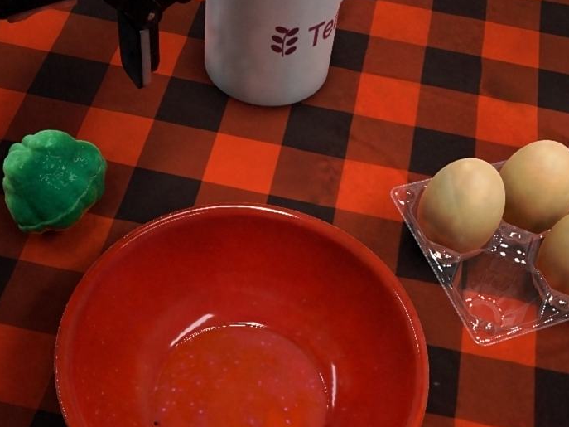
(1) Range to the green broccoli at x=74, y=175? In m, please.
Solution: 0.398 meters
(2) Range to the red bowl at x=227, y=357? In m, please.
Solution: 0.398 meters
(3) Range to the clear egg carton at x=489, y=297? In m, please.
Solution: 0.436 meters
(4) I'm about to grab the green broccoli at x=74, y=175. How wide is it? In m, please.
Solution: 0.050 meters
